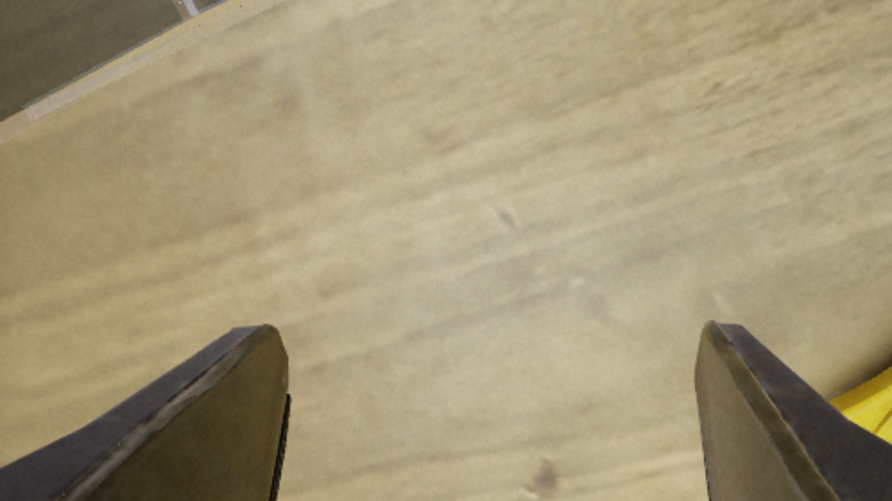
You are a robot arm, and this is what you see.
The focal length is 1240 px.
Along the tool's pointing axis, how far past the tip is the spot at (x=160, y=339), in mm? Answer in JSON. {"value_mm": 73}
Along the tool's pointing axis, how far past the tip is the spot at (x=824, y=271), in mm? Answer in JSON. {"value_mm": 63}
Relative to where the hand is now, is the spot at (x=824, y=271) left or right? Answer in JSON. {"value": "right"}
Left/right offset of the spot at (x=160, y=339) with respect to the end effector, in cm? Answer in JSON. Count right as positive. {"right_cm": -8.2}
